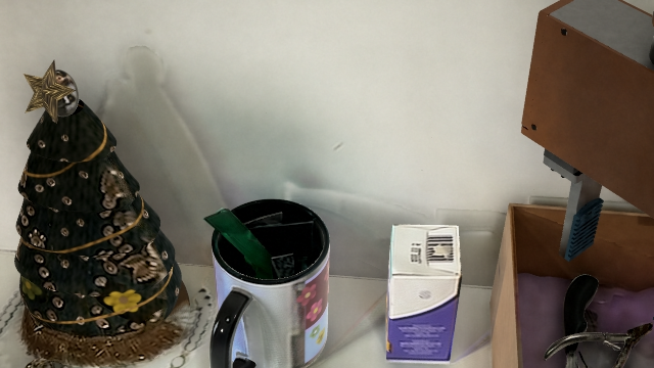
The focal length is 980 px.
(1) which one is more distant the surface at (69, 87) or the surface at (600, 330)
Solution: The surface at (600, 330), it's more distant.
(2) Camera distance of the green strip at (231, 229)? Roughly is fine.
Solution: I'd estimate 67 cm.
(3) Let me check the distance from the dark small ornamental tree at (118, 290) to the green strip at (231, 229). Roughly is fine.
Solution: Best guess: 10 cm.
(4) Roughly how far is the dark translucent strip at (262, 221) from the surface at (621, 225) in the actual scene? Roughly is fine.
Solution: That's roughly 26 cm.
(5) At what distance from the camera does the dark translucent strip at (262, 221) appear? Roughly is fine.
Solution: Somewhere near 68 cm.
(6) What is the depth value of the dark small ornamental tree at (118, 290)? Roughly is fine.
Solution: It's about 69 cm away.
